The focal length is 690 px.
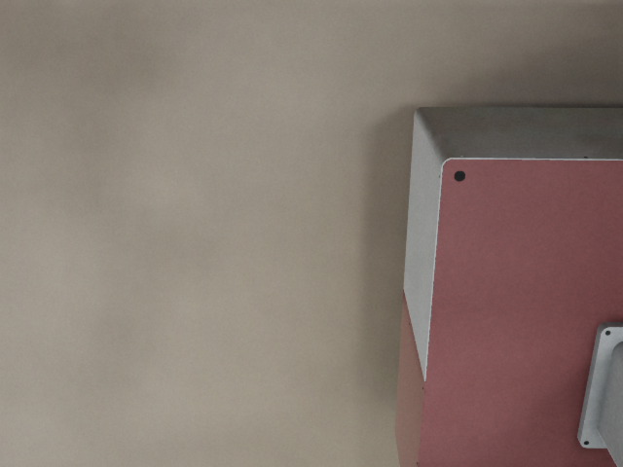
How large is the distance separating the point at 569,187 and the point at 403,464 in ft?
1.74

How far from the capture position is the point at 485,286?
31.72 inches

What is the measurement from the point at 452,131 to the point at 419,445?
0.41 m

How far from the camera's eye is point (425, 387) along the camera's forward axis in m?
0.86

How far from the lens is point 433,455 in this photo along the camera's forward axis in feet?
2.96

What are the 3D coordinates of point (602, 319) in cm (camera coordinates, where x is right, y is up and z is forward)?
(34.4, -10.2, 82.0)

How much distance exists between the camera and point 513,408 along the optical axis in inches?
34.30

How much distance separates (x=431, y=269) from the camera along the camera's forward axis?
31.89 inches

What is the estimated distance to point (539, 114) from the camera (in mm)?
937

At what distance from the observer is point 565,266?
0.79 metres

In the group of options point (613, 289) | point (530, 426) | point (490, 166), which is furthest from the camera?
point (530, 426)

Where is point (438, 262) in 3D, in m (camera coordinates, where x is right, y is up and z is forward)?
(0.146, -0.033, 0.795)

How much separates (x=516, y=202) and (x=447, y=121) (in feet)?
0.60

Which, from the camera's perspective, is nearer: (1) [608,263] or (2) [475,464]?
(1) [608,263]

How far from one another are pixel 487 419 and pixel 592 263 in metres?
0.24

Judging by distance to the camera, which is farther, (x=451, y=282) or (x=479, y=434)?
(x=479, y=434)

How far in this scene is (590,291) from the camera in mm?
805

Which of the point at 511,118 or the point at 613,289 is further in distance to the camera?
the point at 511,118

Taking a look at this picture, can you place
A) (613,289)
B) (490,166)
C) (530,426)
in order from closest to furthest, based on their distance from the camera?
(490,166), (613,289), (530,426)

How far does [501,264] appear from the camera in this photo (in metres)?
0.79

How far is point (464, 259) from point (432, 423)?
9.16 inches

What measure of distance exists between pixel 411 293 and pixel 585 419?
28.0cm

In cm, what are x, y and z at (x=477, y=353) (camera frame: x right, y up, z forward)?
(20.2, -14.6, 84.1)
